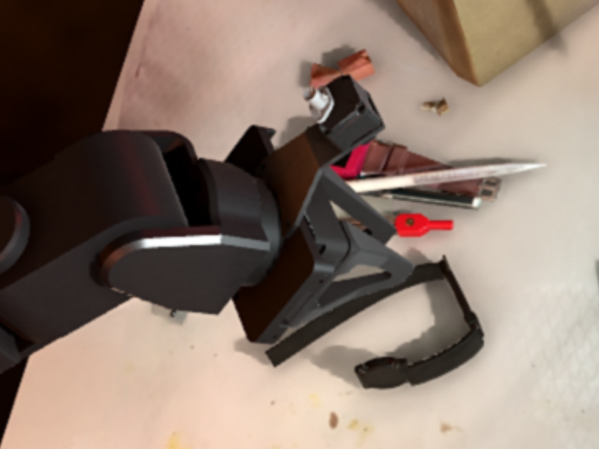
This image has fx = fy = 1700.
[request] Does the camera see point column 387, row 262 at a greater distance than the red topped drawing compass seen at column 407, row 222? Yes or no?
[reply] No
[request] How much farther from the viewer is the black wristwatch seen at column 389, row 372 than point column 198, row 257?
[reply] 0.188 m
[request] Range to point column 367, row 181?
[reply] 1.097 m
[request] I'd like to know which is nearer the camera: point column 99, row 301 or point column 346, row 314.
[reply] Point column 99, row 301
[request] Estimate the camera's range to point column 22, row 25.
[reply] 2.322 m
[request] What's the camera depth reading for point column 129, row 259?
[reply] 0.809 m
